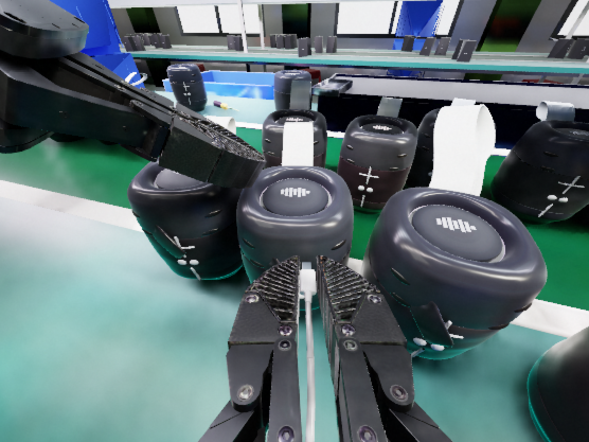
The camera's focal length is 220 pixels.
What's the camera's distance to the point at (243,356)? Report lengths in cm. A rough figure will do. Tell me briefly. 7cm from the camera.
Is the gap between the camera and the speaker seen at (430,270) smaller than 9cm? no
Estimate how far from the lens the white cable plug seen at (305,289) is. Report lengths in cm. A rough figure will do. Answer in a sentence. Its depth is about 15cm.
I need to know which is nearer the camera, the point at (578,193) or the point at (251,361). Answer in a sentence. That would be the point at (251,361).
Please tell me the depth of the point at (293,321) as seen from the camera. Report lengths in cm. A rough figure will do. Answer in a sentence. The point at (293,321) sits about 9cm away.
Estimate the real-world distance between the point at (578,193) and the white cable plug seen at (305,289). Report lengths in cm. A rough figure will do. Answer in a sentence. The distance is about 42cm.
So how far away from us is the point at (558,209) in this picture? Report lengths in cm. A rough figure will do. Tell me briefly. About 32cm from the camera.
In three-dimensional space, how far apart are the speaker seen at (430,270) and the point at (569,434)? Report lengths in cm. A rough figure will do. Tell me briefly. Around 15cm, point to point.
